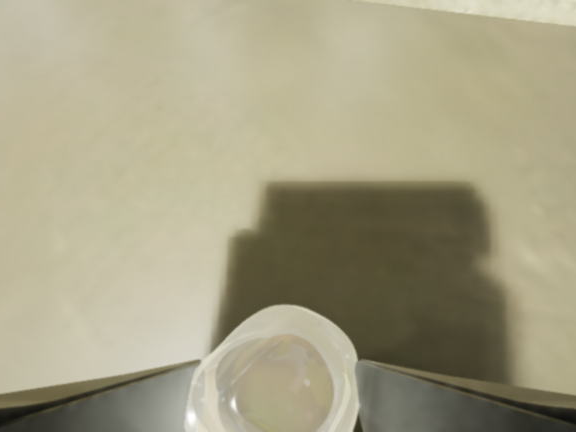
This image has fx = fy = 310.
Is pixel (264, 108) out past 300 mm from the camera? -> No
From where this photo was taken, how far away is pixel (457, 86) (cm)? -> Approximately 18.5 cm
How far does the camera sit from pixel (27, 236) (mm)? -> Approximately 136 mm
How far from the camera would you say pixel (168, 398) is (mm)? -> Approximately 59 mm
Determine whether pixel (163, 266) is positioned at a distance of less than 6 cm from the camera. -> No
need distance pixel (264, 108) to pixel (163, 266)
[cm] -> Approximately 10.0 cm
